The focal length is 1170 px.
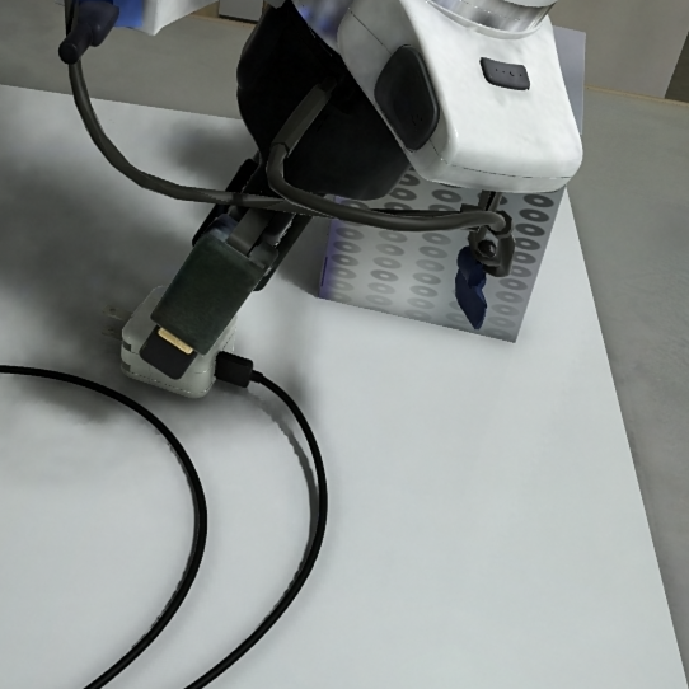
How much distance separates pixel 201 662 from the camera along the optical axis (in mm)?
444

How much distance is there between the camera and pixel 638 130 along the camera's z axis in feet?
2.746

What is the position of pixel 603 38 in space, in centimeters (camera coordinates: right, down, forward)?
(38.3, -45.3, 175.0)

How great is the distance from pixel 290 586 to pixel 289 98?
19.5cm

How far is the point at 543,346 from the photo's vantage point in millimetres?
622

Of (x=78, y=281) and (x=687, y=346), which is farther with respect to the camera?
(x=687, y=346)

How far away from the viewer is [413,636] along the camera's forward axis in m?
0.468

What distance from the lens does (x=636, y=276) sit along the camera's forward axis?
69.6cm

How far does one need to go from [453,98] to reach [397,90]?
2.2cm

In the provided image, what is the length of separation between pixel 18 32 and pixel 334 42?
48.2cm

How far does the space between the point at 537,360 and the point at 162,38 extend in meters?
0.391

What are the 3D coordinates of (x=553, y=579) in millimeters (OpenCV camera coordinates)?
(89, 100, 502)

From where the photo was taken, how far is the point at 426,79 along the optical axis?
370 millimetres

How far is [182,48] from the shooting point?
827 millimetres

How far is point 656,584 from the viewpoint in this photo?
0.508 m

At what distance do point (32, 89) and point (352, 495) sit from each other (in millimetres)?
374

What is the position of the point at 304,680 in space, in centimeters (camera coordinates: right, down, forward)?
(-1.5, 12.8, 44.5)

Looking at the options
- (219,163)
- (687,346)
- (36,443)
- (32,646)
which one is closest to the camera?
(32,646)

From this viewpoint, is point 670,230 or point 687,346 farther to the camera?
point 670,230

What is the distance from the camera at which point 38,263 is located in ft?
2.000

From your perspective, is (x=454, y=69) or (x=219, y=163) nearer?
(x=454, y=69)

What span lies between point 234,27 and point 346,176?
46.7cm

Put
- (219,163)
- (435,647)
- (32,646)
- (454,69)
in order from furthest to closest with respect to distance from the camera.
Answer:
(219,163) > (435,647) > (32,646) > (454,69)
